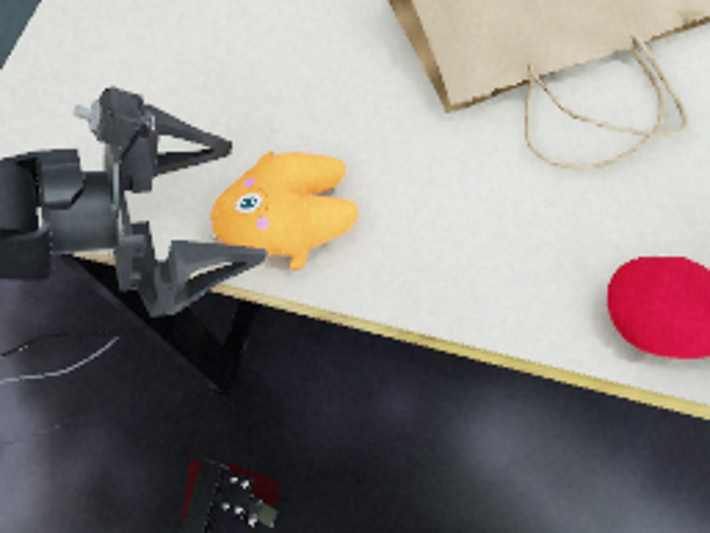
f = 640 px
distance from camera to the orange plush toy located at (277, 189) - 48.9 cm.
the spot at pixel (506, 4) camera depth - 54.0 cm.
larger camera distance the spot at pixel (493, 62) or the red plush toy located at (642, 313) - The spot at pixel (493, 62).
